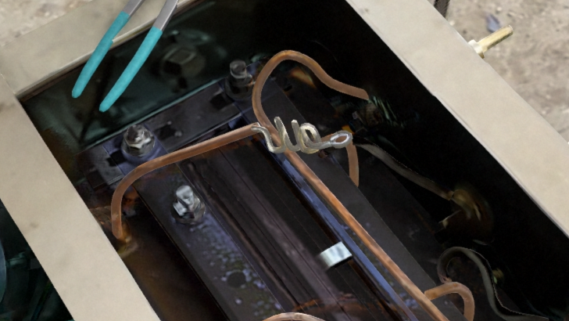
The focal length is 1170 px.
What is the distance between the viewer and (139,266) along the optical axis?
95.5cm

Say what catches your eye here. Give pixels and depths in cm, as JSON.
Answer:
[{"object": "teal handled metal snips", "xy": [124, 79], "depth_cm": 87.4}]

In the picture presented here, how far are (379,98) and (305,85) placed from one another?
0.413ft

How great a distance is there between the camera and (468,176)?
0.881 metres

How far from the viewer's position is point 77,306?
775 millimetres

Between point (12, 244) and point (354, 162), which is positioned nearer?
point (12, 244)

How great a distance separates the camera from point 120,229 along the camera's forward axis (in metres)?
0.950

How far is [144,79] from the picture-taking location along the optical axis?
3.148 ft

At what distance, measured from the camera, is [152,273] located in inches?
37.43

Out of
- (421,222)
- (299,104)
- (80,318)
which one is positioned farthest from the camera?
(299,104)

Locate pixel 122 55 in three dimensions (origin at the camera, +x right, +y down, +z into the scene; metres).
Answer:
(-0.129, -0.084, 0.924)

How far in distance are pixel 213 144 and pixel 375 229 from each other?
15.2cm

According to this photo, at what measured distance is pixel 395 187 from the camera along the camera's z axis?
989 mm

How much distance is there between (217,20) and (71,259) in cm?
26.4

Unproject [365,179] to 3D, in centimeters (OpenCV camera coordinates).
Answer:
(6.8, 1.6, 99.5)

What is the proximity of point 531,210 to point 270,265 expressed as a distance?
0.202m

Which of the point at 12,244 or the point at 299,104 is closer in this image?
the point at 12,244

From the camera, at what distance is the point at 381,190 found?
0.988 metres
